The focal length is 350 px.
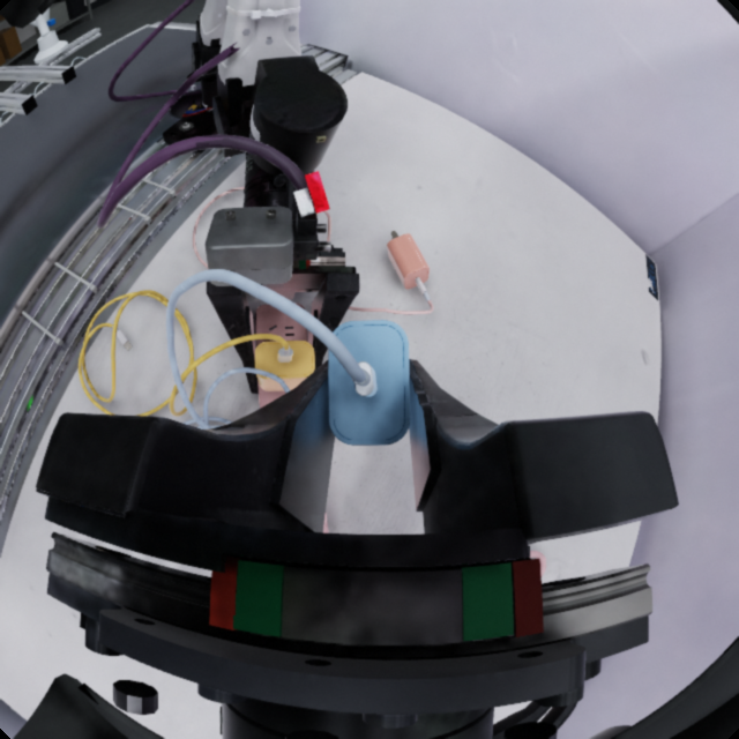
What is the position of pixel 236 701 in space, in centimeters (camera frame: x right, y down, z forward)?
(-1.5, 3.8, 2.6)

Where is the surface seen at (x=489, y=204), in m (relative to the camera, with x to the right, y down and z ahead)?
(0.169, -0.233, 0.447)

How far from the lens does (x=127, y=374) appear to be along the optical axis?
276 millimetres

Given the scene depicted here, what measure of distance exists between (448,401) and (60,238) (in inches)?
18.15

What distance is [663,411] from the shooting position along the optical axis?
0.445 metres

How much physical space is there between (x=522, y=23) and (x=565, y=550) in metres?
0.782

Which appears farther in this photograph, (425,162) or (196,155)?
(425,162)

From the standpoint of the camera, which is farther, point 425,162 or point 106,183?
point 425,162

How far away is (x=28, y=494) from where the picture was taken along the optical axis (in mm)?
214

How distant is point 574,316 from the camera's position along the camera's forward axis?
0.428 m

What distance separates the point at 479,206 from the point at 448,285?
0.515 feet

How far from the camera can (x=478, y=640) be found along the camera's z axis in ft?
0.079

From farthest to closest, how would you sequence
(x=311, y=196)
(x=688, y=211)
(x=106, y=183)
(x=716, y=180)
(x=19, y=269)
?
(x=688, y=211) → (x=716, y=180) → (x=106, y=183) → (x=19, y=269) → (x=311, y=196)

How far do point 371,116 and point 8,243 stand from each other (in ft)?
1.804

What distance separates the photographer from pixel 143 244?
1.099 ft

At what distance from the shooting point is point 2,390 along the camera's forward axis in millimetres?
231

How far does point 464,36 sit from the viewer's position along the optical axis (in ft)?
1.348

